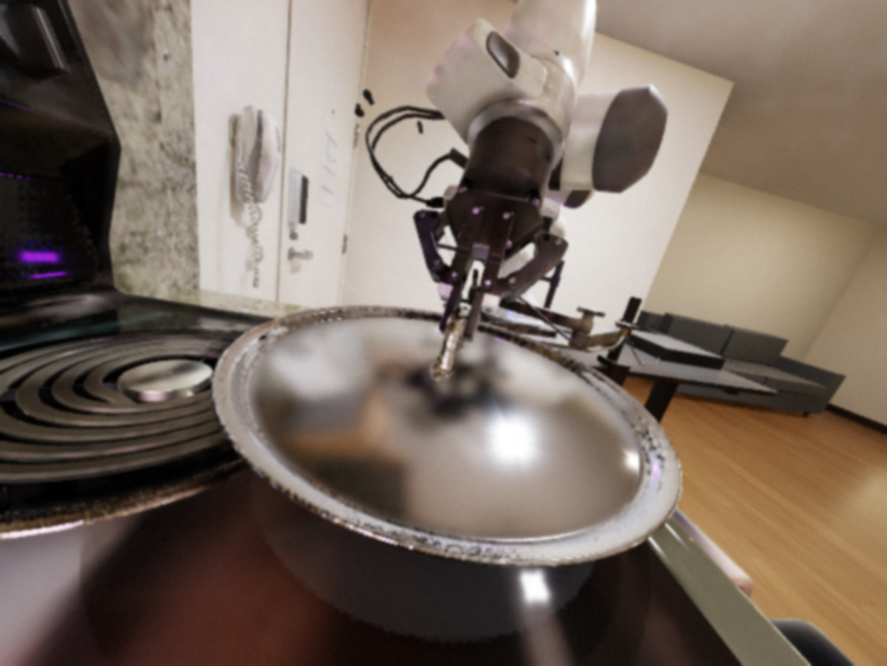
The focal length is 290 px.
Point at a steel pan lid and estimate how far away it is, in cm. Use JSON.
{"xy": [494, 450], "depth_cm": 14.5}
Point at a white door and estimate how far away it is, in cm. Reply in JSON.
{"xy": [319, 22], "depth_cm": 100.6}
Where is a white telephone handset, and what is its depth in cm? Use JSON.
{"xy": [265, 168], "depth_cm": 68.5}
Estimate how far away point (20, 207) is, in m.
0.257
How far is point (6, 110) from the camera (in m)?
0.222
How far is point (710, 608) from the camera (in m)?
0.136
